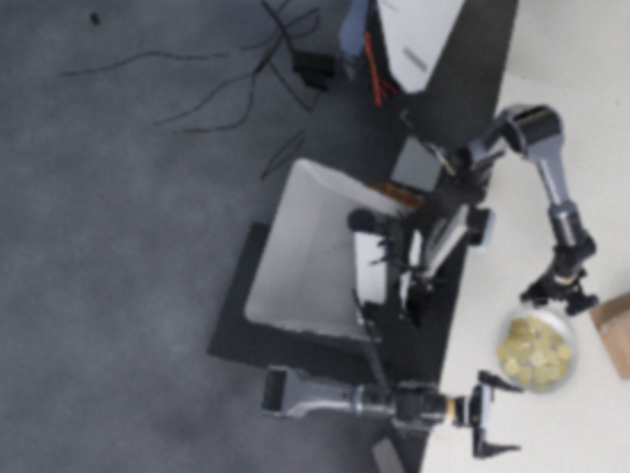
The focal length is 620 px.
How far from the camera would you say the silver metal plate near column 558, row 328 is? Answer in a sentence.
It's about 1.44 m away.
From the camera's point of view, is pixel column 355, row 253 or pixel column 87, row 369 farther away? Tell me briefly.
Pixel column 87, row 369.
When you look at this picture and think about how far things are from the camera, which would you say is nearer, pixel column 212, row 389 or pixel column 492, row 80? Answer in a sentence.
The nearer one is pixel column 212, row 389.
